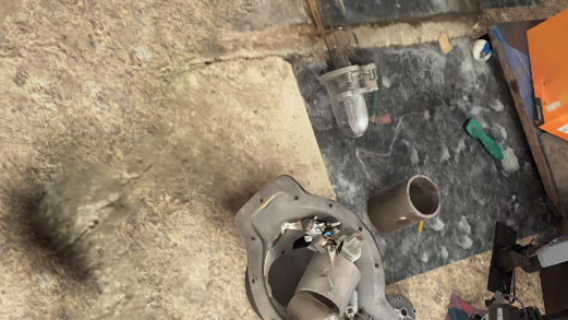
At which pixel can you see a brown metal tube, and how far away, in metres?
[413,197], 2.405 metres

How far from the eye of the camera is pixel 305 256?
2192 mm

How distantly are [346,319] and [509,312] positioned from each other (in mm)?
390

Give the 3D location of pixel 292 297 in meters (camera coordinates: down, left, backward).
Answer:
(0.296, -0.019, -2.048)

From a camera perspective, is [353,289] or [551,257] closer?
[353,289]

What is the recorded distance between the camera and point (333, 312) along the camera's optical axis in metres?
2.012

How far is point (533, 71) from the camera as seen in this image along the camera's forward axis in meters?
2.727

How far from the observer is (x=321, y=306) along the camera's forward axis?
2024 millimetres

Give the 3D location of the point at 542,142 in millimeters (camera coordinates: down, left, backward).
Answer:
(-49, -728, -2670)

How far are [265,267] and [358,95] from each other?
0.539 m

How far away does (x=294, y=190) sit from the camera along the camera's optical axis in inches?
82.57

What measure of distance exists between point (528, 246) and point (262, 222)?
877 mm

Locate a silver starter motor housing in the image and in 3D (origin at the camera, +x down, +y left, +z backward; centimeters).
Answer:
(348, 108), at (-12.9, -16.1, -237.9)

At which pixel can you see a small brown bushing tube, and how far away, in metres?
(303, 309), 2.025 metres

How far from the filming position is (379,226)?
2.388 metres

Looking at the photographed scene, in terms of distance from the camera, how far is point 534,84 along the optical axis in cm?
270.8

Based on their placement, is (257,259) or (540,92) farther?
(540,92)

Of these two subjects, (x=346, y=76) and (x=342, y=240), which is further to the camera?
(x=346, y=76)

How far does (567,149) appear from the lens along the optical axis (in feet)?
8.935

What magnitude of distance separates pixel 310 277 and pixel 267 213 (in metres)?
0.168
